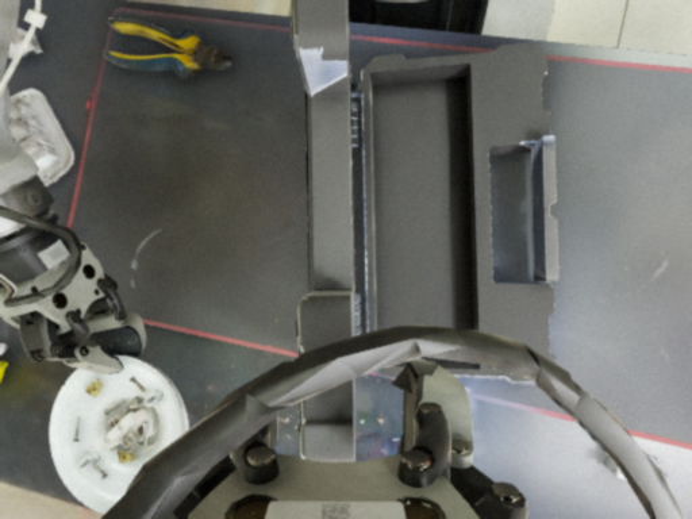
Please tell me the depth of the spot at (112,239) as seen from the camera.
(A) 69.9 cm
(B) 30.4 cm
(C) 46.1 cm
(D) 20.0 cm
(C)
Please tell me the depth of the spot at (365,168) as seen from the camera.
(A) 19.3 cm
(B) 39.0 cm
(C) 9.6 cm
(B)
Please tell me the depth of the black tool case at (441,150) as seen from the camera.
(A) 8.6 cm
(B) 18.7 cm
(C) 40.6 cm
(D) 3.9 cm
(C)
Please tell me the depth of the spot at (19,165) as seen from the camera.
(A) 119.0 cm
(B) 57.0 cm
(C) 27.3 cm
(C)
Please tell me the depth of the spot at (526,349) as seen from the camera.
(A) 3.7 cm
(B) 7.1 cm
(B)
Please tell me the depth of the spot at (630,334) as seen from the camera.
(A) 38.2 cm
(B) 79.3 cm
(A)
